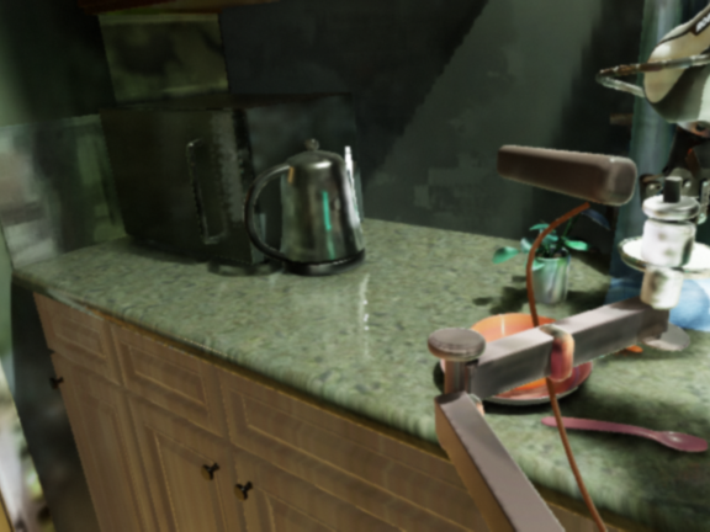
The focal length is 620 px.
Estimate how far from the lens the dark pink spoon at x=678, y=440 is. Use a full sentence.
The distance between the lens and the dark pink spoon at x=678, y=440 is 0.613 m.

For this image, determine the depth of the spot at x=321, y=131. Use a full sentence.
Along the camera's viewing axis, the spot at x=321, y=131 is 1.308 m out.

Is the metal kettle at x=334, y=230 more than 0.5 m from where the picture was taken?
yes

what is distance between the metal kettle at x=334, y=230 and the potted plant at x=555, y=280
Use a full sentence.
From the metal kettle at x=334, y=230 to the potted plant at x=555, y=280 it is 0.419 m.

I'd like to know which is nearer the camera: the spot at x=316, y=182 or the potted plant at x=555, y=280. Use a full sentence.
Between the spot at x=316, y=182 and the potted plant at x=555, y=280, the one closer to the camera is the potted plant at x=555, y=280.

